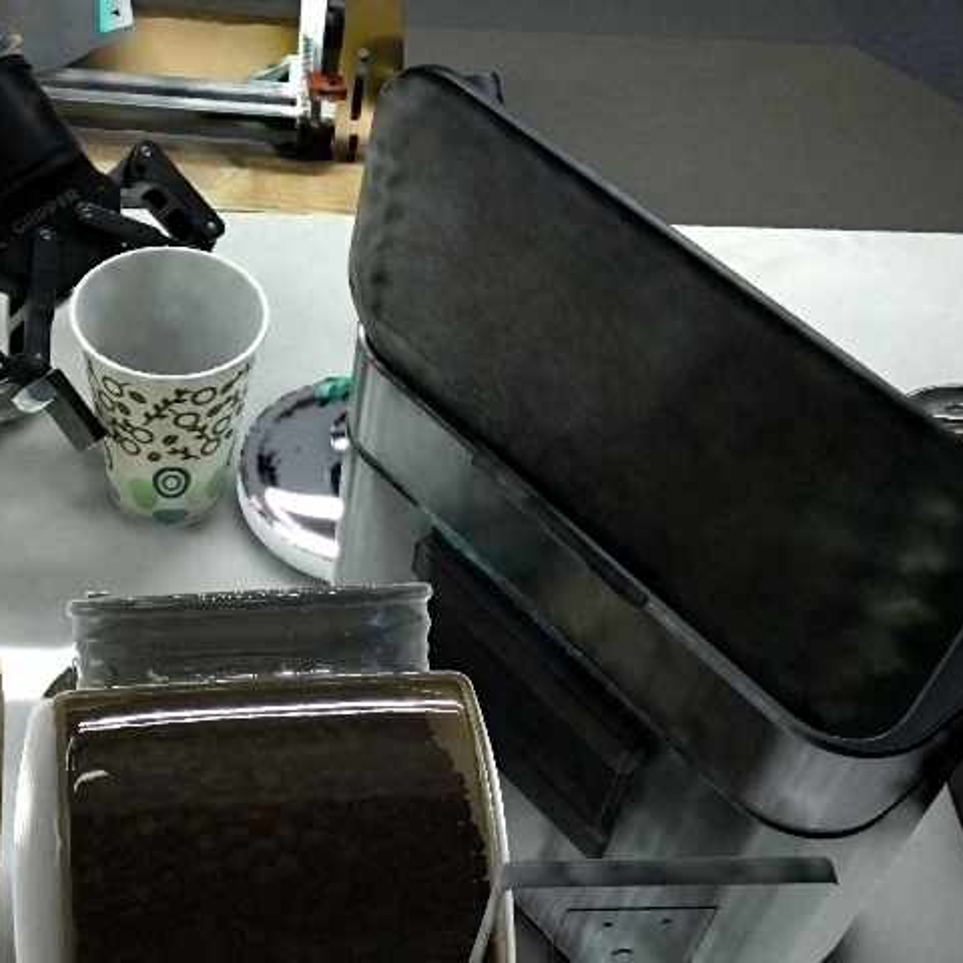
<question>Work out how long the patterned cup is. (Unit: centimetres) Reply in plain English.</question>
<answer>The true length of the patterned cup, not its pixel size, is 12.8 cm.</answer>
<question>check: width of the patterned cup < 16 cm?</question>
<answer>Yes</answer>
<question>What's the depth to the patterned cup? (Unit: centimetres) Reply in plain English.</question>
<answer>The patterned cup lies at roughly 79.0 cm from the camera.</answer>
